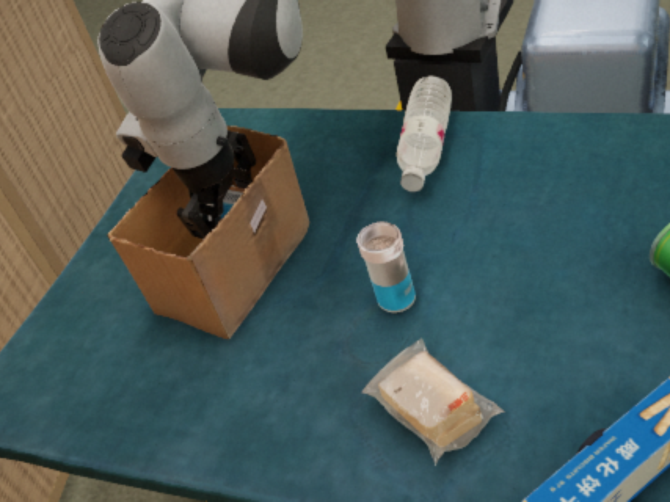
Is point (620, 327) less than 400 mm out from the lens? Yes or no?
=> No
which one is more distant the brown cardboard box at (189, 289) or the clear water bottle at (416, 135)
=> clear water bottle
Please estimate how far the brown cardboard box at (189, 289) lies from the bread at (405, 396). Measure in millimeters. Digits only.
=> 298
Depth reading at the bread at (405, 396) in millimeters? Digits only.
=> 814
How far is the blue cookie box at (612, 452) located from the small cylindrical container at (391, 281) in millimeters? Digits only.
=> 315
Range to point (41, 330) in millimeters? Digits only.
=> 1084
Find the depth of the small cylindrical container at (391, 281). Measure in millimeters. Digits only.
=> 933
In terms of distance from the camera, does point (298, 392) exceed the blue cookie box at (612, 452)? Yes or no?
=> Yes
